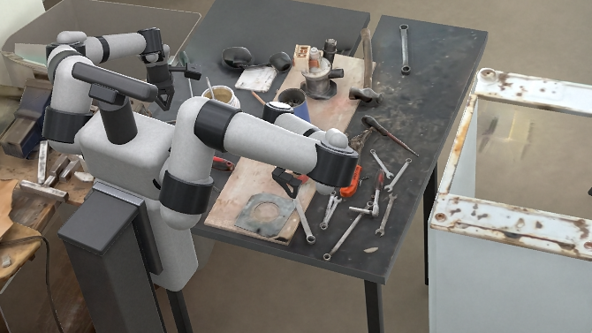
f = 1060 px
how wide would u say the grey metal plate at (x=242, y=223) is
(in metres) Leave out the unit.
0.11
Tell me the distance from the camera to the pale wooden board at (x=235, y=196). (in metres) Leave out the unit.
2.62
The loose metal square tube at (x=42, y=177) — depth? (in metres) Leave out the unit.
2.83
